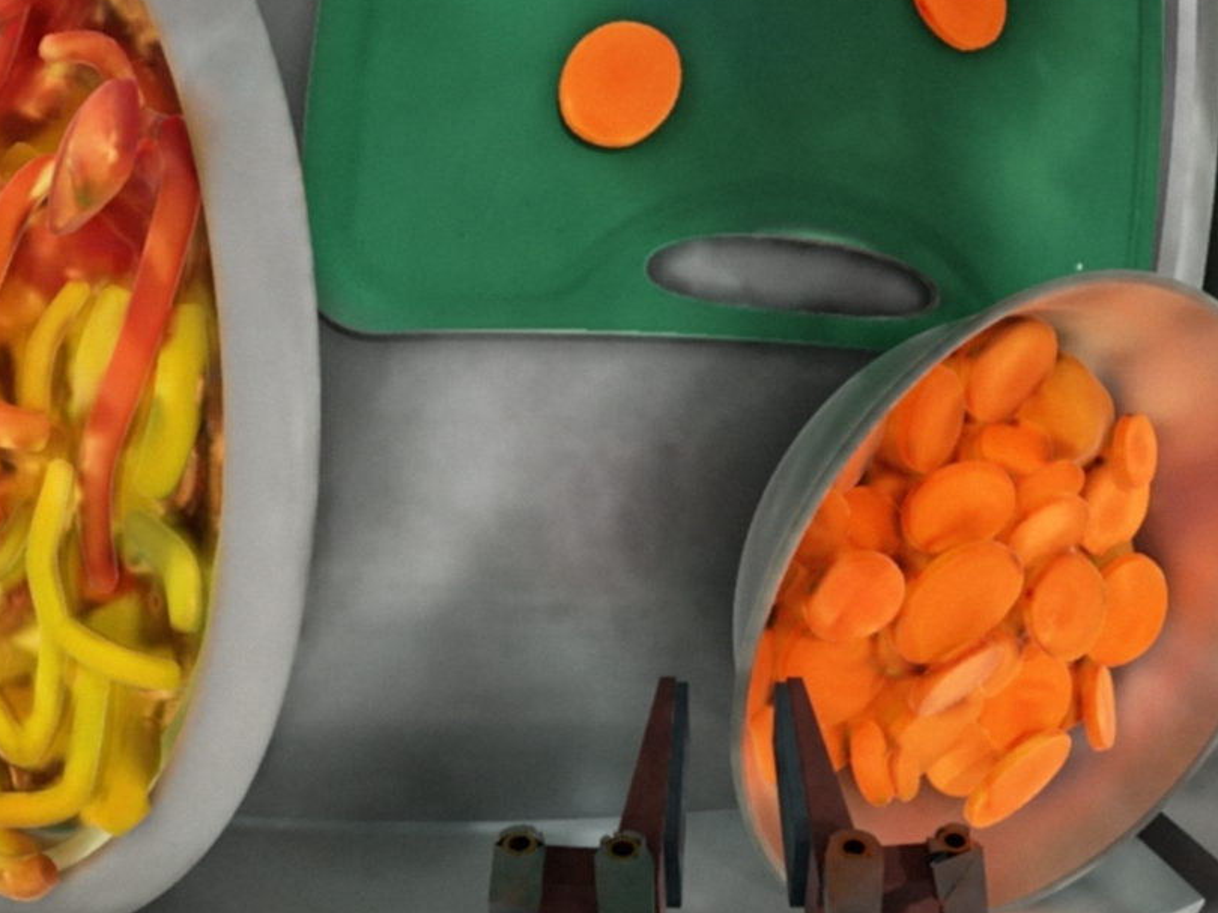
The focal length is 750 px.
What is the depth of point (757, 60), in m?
0.197
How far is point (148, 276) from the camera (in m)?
0.115
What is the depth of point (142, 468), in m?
0.132
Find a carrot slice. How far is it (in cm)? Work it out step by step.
Position in the image: (955, 588)
Edge pixels: (900, 654), (1008, 547)
Apparent span = sqrt((1008 - 900)**2 + (654 - 547)**2) = 152 px
Physical span ~ 4.6 cm
Distance = focal length * physical span / apparent span = 750 * 4.6 / 152 = 22.7 cm
